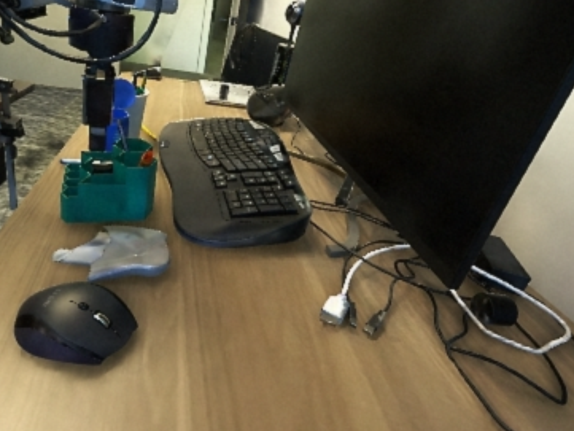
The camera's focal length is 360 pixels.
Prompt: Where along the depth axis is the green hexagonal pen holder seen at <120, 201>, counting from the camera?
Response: 0.462 metres

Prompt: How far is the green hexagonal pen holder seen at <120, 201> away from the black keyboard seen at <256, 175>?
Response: 0.228 metres

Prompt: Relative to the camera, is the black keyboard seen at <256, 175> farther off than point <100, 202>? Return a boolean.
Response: true

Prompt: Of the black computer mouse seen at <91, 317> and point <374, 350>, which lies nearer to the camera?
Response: the black computer mouse seen at <91, 317>

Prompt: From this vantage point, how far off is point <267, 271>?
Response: 0.479 metres

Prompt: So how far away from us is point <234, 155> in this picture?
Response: 0.661 metres

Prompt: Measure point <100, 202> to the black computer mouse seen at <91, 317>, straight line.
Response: 0.196 metres

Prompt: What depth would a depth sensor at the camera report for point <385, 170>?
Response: 0.484 metres

